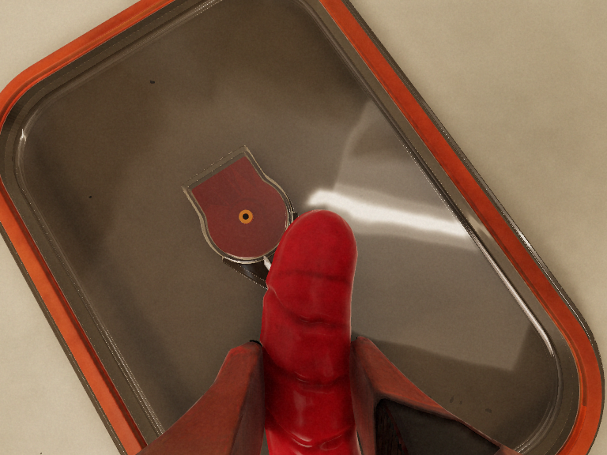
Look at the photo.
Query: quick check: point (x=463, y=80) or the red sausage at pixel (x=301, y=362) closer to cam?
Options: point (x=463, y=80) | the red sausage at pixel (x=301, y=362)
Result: the red sausage at pixel (x=301, y=362)
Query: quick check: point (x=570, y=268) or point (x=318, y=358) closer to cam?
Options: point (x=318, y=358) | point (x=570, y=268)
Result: point (x=318, y=358)
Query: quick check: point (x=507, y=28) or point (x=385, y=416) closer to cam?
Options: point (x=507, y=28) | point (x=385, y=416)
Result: point (x=385, y=416)
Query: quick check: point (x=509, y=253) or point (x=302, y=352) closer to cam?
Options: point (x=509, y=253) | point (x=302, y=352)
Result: point (x=302, y=352)
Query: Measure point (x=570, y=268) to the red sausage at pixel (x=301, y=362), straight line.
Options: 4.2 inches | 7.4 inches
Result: 4.2 inches
